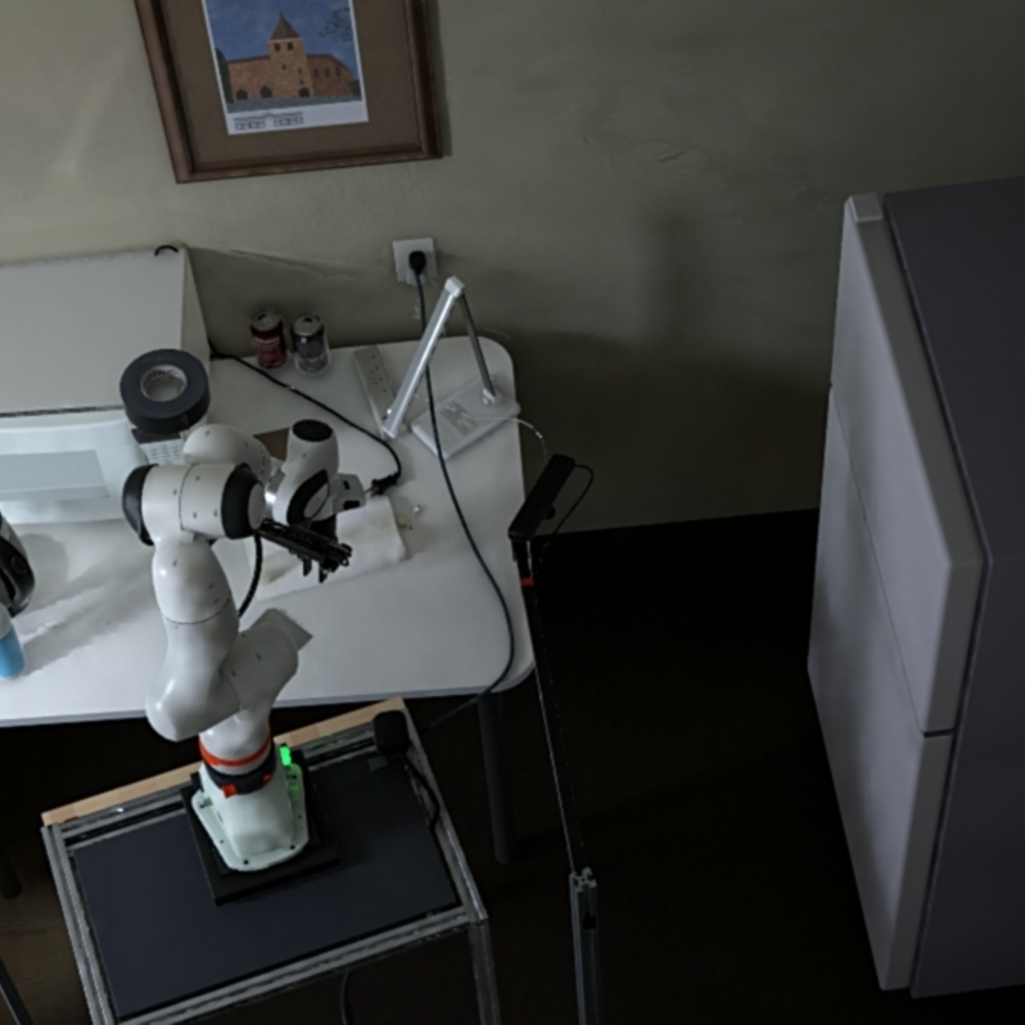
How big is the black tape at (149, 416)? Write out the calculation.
Actual size ≈ 15.1 cm
Edges: (122, 402), (207, 381)
Apparent size = √((207 − 122)² + (402 − 381)²) = 88 px
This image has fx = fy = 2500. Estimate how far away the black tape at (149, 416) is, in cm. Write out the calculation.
Distance from the camera = focal length × actual size ÷ apparent size = 2500 × 15.1 ÷ 88 = 429.0 cm
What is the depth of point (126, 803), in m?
4.232
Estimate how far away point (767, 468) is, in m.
5.292
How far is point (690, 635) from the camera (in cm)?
524.0
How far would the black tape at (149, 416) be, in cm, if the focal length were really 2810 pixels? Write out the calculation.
Distance from the camera = focal length × actual size ÷ apparent size = 2810 × 15.1 ÷ 88 = 482.2 cm
